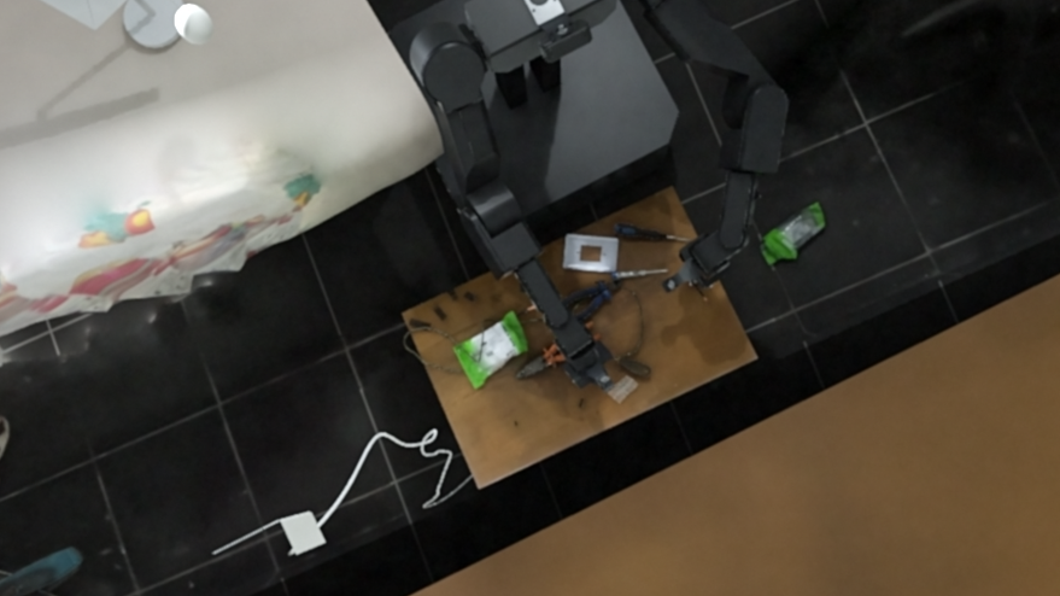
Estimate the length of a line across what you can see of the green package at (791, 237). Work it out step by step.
True size ~ 19.1 cm
Opposite edges: (765, 258), (822, 214)
Size in pixels = sqrt((822 - 765)**2 + (258 - 214)**2) = 72 px
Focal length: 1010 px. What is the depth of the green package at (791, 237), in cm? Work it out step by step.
Depth = focal length * true size / size in pixels = 1010 * 19.1 / 72 = 267.9 cm
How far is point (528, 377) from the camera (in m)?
2.297
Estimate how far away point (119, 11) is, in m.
2.289
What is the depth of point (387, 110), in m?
2.195
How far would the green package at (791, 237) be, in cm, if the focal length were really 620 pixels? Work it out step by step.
Depth = focal length * true size / size in pixels = 620 * 19.1 / 72 = 164.5 cm
